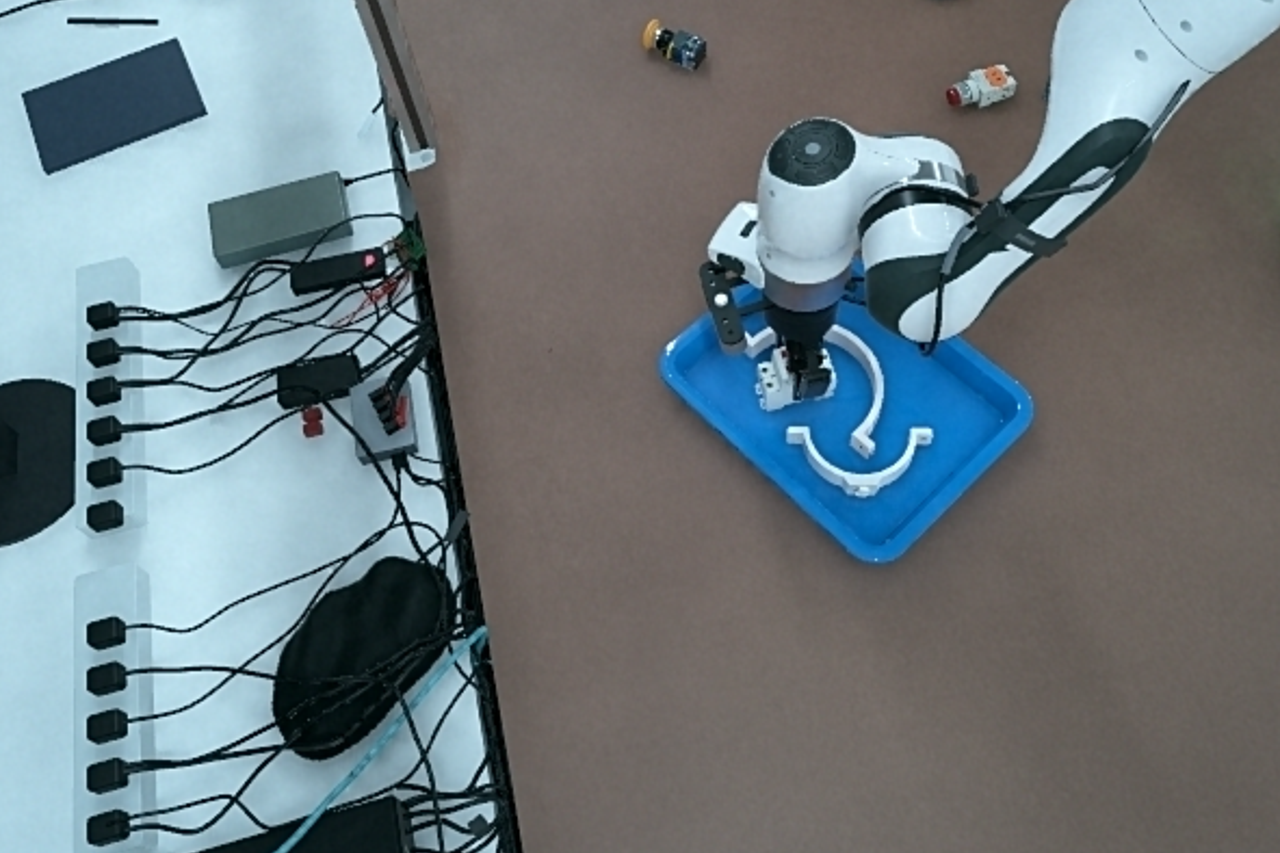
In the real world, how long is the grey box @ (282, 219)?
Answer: around 0.16 m
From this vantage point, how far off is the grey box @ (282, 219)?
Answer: around 1.39 m
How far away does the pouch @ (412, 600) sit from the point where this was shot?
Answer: around 1.12 m
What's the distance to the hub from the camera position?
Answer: around 1.24 m
